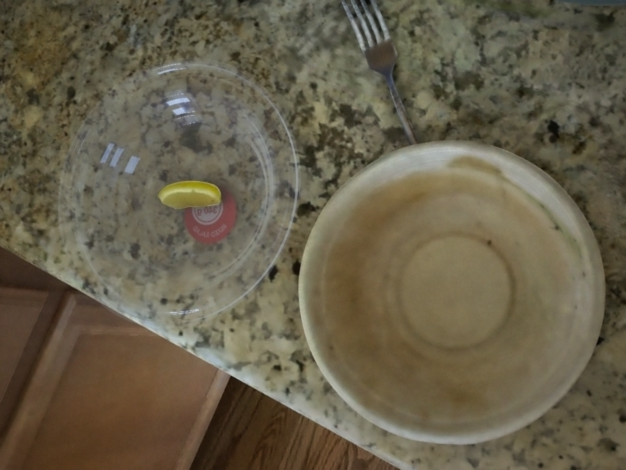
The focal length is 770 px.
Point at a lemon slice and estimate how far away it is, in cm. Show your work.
Position in the image: (182, 194)
Edge pixels: (159, 197), (220, 191)
Size in pixels = √((220 - 159)² + (197 - 191)²) = 61 px
Physical size ≈ 5.5 cm
Distance from the camera = focal length × physical size / size in pixels = 770 × 5.5 / 61 = 69.4 cm
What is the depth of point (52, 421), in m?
1.051
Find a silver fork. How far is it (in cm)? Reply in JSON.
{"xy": [382, 52], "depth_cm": 62.7}
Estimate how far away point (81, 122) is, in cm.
72.3
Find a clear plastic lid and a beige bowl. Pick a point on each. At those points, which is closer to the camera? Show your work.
Clear plastic lid: at (211, 126), depth ≈ 67.1 cm
Beige bowl: at (449, 330), depth ≈ 57.5 cm
Comparison: 57.5 < 67.1
Closer to the camera: beige bowl
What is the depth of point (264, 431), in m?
1.586
